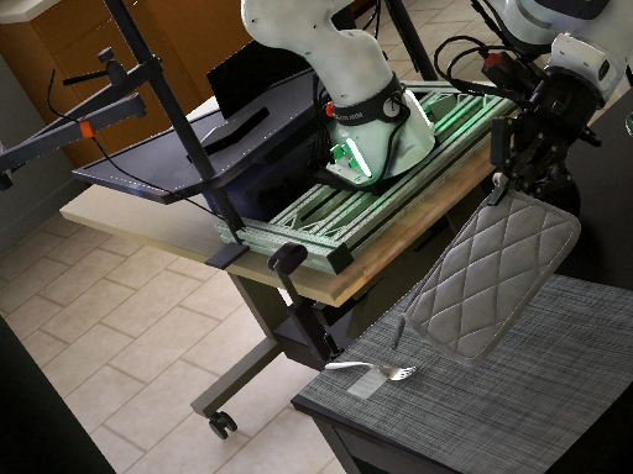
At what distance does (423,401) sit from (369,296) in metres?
0.459

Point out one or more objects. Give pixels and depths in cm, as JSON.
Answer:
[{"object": "silver fork", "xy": [393, 375], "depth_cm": 150.0}, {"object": "grey pot holder", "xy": [498, 236], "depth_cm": 133.1}]

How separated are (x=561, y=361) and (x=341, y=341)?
1379 mm

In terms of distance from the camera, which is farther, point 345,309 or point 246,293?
point 246,293

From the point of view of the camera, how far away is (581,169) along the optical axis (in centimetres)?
173.3

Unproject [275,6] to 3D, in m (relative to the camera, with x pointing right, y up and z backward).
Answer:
(-0.064, 0.358, -1.775)

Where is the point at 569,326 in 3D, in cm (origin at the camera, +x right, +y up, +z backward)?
(31.4, -11.1, -141.8)

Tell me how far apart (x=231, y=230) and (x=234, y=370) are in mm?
1010

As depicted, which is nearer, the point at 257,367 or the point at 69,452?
the point at 69,452

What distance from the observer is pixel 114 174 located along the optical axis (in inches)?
90.97

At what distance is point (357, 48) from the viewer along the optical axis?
1.846 m

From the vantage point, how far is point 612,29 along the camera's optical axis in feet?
4.573

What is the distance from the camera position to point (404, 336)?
1.573 metres

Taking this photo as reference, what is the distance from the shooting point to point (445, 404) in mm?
1403

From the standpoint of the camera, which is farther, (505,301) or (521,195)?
(521,195)

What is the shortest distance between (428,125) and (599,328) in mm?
692

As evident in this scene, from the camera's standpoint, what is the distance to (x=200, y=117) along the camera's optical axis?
2359 millimetres

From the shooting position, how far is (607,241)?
153.8 centimetres
